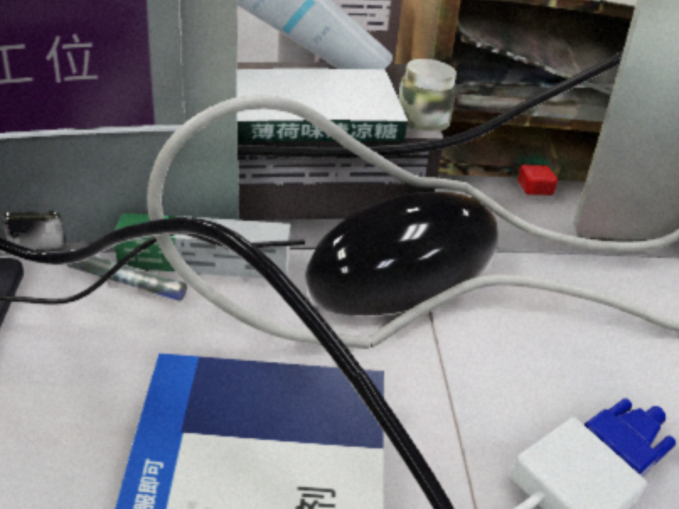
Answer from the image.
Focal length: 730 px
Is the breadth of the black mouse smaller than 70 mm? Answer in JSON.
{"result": true}
